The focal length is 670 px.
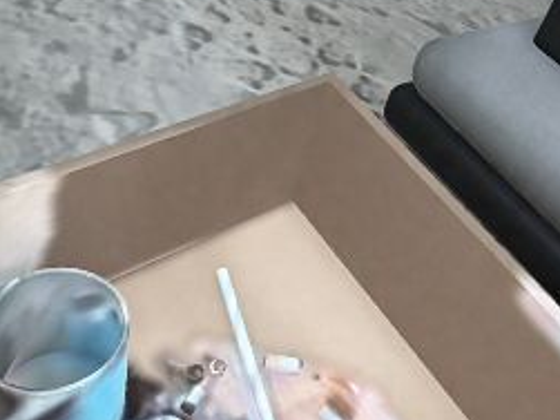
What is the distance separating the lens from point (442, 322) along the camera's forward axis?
2.251ft

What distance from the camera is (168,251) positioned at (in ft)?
2.519

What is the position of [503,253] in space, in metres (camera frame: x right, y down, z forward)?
(0.205, 0.040, 0.599)

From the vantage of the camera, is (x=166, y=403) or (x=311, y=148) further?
(x=311, y=148)

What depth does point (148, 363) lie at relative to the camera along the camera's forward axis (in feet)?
2.244

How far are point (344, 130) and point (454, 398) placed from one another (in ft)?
1.006

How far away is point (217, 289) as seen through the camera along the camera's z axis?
75.4 centimetres

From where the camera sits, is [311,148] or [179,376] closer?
[179,376]

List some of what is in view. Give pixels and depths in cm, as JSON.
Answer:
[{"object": "blue mug", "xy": [43, 329], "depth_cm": 63.6}, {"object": "long silver tube", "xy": [262, 403], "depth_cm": 66.2}]

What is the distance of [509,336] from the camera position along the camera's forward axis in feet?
2.006

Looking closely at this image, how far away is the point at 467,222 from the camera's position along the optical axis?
618mm

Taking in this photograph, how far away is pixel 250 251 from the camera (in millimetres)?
797

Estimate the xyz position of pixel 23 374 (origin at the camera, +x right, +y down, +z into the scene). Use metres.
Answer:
(-0.227, 0.146, 0.652)

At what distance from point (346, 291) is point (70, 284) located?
316mm

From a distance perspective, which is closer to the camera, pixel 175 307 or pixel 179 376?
pixel 179 376

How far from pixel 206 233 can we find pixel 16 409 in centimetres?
30.6

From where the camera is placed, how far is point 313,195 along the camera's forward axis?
817 millimetres

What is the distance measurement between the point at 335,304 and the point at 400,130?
272 mm
